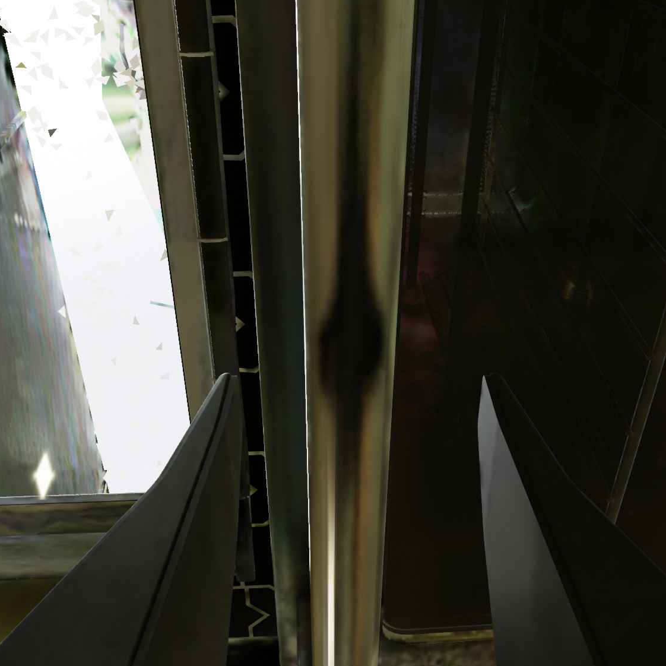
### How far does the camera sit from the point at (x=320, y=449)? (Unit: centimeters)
13.3 centimeters

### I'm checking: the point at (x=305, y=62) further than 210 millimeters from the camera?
No

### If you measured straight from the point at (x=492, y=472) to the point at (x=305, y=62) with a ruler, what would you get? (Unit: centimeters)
6.8 centimeters

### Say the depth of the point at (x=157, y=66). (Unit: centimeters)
62.4 centimeters

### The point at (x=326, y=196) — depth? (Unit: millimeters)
106 millimeters

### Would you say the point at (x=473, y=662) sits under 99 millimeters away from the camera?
No

